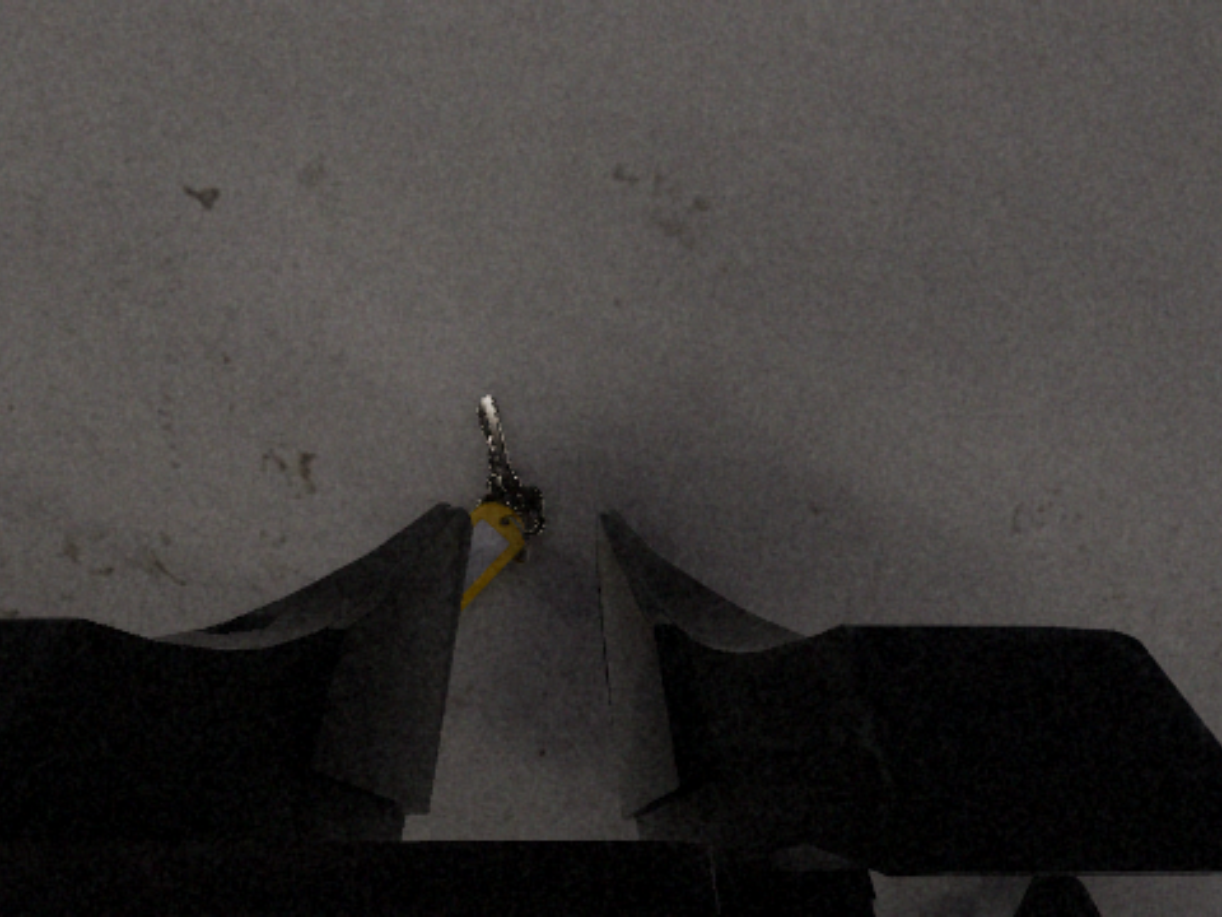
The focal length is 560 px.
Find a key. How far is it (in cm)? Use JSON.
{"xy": [492, 531], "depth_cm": 19.8}
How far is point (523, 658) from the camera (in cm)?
20.7
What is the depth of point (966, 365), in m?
0.21
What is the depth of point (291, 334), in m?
0.19
